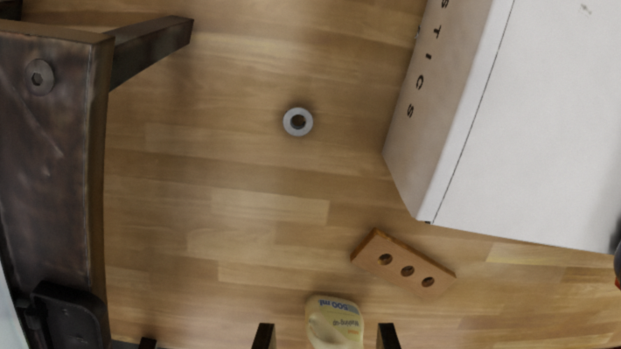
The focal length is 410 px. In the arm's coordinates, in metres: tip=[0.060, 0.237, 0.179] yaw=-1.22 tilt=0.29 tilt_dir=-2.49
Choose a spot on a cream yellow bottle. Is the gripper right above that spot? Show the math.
Cream yellow bottle: at (333, 339)
Where the gripper would land: (306, 167)
Error right in the image ~ 0.018 m
Error up in the image ~ -0.151 m
Image right, in the arm's axes = (cos(yaw), sin(yaw)) = (cos(-1.22), sin(-1.22)) = (0.344, -0.939)
Image up, in the arm's axes = (-sin(yaw), cos(yaw)) = (0.939, 0.344)
Move = error right * image right + error up * image up = 0.018 * (0.344, -0.939) + (-0.151) * (0.939, 0.344) = (-0.136, -0.069) m
New position = tip + move = (0.060, 0.237) + (-0.136, -0.069) = (-0.076, 0.168) m
Distance to move = sqrt((-0.136)**2 + (-0.069)**2) = 0.153 m
Lined up (within 0.02 m)? 0.153 >= 0.02, so no
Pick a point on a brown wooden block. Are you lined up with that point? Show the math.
Brown wooden block: at (405, 253)
Where the gripper would land: (306, 167)
Error right in the image ~ 0.093 m
Error up in the image ~ -0.089 m
Image right, in the arm's axes = (cos(yaw), sin(yaw)) = (cos(-1.22), sin(-1.22)) = (0.344, -0.939)
Image up, in the arm's axes = (-sin(yaw), cos(yaw)) = (0.939, 0.344)
Move = error right * image right + error up * image up = 0.093 * (0.344, -0.939) + (-0.089) * (0.939, 0.344) = (-0.052, -0.118) m
New position = tip + move = (0.060, 0.237) + (-0.052, -0.118) = (0.008, 0.119) m
Distance to move = sqrt((-0.052)**2 + (-0.118)**2) = 0.129 m
Lined up (within 0.02 m)? 0.129 >= 0.02, so no
